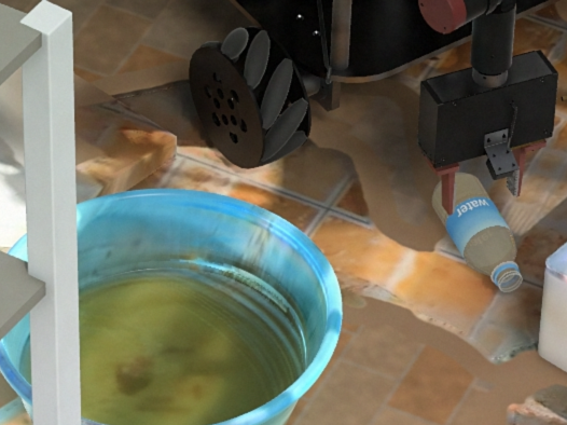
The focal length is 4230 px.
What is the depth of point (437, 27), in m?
4.298
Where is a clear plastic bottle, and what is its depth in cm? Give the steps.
Position in the image: (483, 255)
Endpoints: (457, 248), (503, 220)
Span in pixels = √((503 - 457)² + (248 - 220)²) = 54 px
Actual span ≈ 5.8 cm
Depth = focal length × actual span / span in pixels = 4230 × 5.8 / 54 = 454.3 cm
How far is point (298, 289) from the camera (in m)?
4.416
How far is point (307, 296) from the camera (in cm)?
439.9
